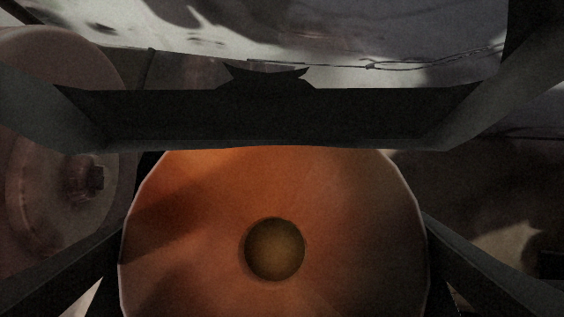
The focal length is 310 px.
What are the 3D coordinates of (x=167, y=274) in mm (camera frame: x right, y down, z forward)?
(-32, 32, 86)

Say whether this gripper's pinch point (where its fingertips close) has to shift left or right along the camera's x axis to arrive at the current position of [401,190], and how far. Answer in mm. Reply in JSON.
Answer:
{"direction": "right", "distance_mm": 38}

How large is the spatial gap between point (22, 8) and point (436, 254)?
0.87 meters

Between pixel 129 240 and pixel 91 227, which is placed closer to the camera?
pixel 129 240

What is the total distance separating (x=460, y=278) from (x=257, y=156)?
0.06 meters

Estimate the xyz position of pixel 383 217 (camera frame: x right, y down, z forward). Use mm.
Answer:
(29, 17, 89)

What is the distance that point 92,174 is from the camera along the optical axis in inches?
6.63

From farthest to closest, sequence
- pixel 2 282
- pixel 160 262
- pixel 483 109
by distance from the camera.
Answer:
pixel 160 262 → pixel 2 282 → pixel 483 109

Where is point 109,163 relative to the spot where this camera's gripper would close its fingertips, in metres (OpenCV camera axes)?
(-0.111, -0.020, 0.093)

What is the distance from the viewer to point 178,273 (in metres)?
0.09

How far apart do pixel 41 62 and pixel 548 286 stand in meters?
0.20

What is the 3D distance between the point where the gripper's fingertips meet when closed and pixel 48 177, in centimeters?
11.8

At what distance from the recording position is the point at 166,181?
0.300 ft

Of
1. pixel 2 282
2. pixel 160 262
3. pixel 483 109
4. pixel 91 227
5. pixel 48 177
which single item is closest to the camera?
pixel 483 109

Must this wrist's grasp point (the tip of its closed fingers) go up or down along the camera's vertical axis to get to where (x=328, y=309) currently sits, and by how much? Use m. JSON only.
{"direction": "down", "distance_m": 0.018}

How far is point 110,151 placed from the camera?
0.054ft

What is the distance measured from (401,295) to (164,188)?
0.07 m

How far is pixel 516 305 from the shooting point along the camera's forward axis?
0.06m

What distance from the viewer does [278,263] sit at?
9.9 centimetres

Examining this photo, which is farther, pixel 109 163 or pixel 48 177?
pixel 109 163

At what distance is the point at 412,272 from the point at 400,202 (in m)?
0.02

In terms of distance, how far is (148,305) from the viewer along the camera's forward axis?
0.08m

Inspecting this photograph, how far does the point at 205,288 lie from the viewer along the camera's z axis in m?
0.09

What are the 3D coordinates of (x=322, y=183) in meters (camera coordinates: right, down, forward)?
(0.012, 0.007, 0.091)

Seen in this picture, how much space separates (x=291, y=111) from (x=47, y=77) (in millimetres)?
177

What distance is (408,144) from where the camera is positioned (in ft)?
0.06
